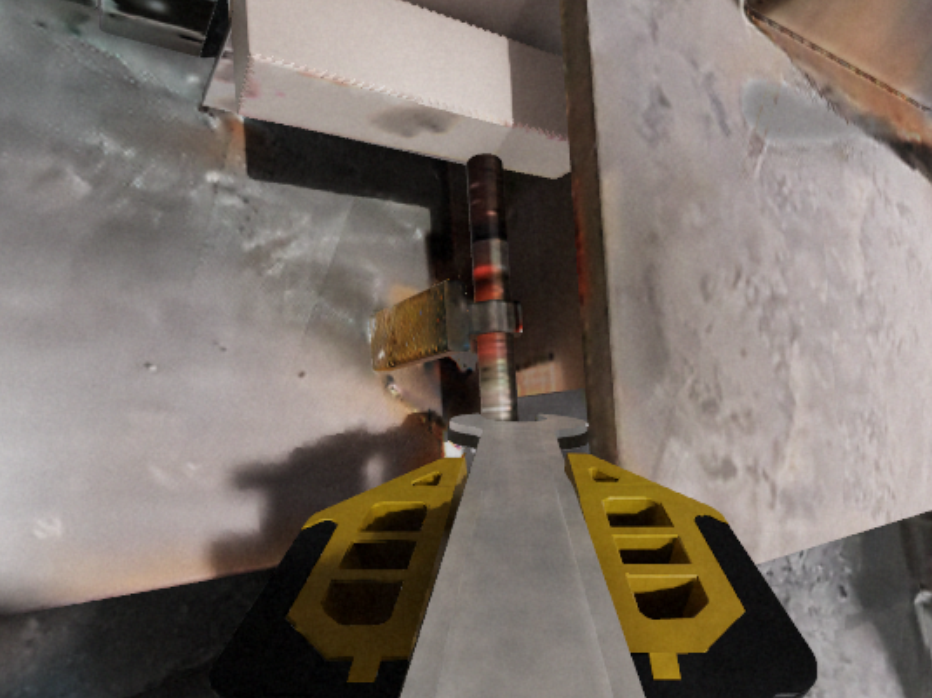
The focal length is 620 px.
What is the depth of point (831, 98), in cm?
26.2
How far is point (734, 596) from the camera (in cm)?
9.2
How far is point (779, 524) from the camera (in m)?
0.223
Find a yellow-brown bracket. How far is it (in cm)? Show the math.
Location: (431, 338)
Endpoints: (433, 285), (451, 354)
Apparent size = √((451 - 433)² + (354 - 285)²) = 71 px
Physical size ≈ 3.0 cm
Distance from the camera = focal length × physical size / apparent size = 620 × 3.0 / 71 = 26.2 cm
